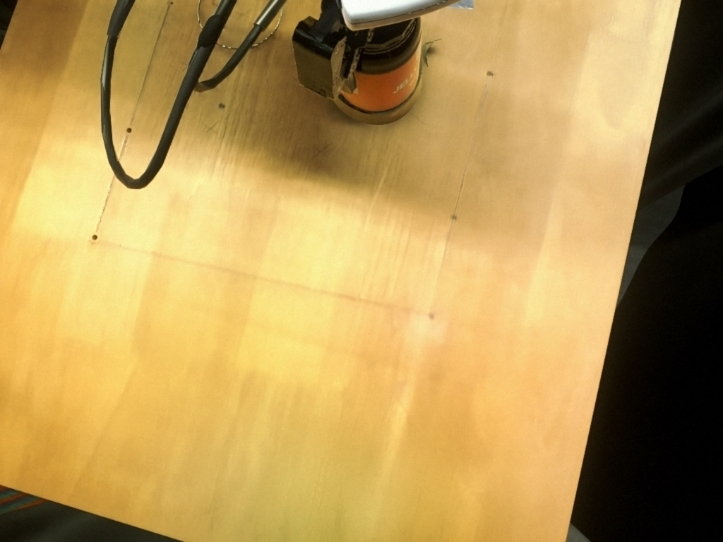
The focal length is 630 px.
[request] At what distance from the camera does pixel column 303, row 292 appear? Answer in m. Answer in JSON.
[reply] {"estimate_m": 0.542}
[request] Give me the depth of pixel column 70, row 460. Answer in m. Answer in JSON.
[reply] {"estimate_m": 0.533}
[request] How far are pixel column 70, row 460 and pixel column 80, row 255 from each other? Answer in m. Answer in JSON.
[reply] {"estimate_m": 0.176}
